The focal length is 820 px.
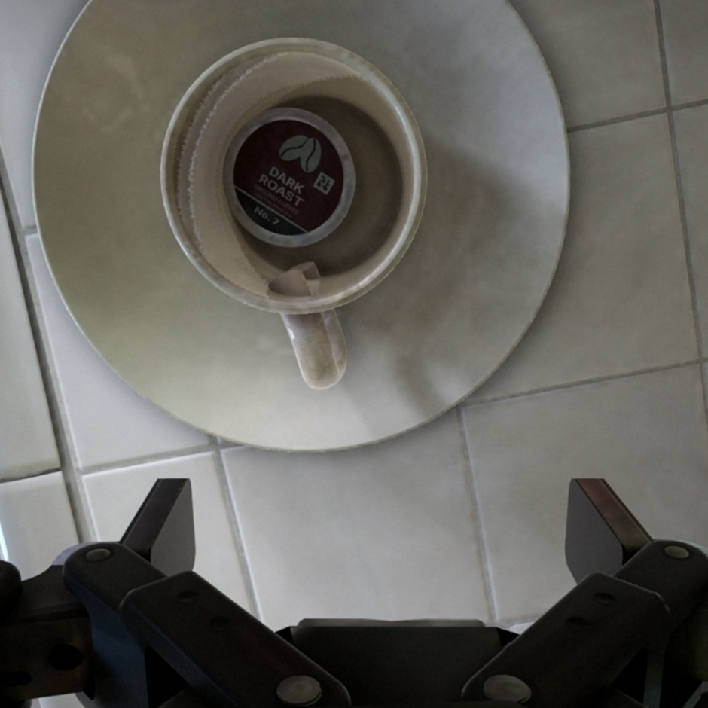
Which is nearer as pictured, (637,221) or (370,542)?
(637,221)

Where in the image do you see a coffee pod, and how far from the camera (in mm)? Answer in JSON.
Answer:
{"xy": [279, 169], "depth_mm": 299}

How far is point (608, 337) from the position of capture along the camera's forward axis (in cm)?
37.0

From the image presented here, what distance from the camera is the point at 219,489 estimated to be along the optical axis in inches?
15.09

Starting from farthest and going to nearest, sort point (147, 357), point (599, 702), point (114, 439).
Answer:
point (114, 439) > point (147, 357) > point (599, 702)

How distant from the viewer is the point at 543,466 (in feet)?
1.249

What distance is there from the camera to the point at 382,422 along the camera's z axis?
350 mm

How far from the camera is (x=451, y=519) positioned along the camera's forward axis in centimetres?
38.5

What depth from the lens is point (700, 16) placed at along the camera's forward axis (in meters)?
0.347

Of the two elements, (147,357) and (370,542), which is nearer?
(147,357)

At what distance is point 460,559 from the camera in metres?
0.389

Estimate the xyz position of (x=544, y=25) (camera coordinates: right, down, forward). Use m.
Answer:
(0.080, -0.138, 0.348)

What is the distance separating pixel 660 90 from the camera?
35.2cm

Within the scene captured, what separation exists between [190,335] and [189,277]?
0.083 ft

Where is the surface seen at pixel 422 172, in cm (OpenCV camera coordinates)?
(2.1, -5.6, 25.2)

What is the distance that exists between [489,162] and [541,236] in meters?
0.039

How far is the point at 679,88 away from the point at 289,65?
18.0 centimetres

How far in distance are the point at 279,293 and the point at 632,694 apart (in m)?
0.183
